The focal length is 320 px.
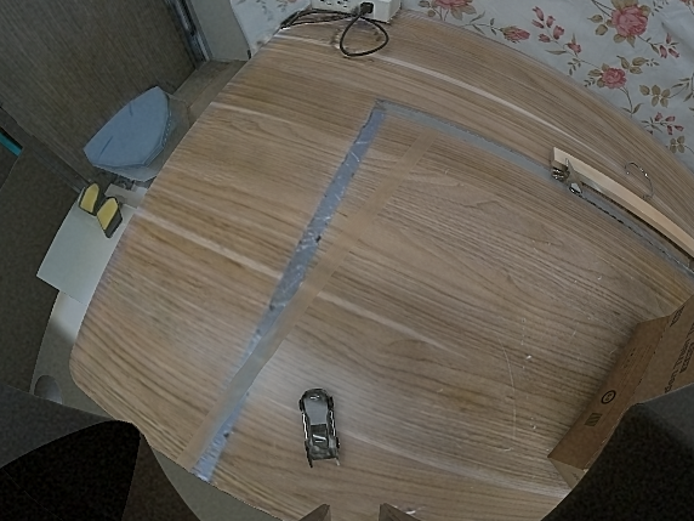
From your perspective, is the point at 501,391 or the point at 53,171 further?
the point at 53,171

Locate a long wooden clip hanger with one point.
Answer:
[626,198]

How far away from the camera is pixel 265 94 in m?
0.379

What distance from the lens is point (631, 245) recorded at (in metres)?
0.318

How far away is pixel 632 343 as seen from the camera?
266 millimetres

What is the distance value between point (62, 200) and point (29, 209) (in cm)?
18.7

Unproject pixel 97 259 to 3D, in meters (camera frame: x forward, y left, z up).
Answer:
(0.954, 0.924, 0.023)

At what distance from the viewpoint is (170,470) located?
956mm

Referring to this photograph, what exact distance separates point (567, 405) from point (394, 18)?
607 millimetres

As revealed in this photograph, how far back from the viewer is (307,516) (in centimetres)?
6.8

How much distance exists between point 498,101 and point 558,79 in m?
0.177

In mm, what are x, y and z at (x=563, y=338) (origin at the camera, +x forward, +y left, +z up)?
(283, -231, -78)

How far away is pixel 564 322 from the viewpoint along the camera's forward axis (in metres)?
0.288

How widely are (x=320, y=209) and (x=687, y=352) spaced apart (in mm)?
364

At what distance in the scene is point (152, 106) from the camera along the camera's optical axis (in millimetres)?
970

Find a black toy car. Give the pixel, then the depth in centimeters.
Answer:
(323, 442), 23.9 centimeters

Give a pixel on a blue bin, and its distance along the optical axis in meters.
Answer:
[143,140], 0.917 meters

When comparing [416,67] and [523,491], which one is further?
[416,67]

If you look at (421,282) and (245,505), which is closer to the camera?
(421,282)

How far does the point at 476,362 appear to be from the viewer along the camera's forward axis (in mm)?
278
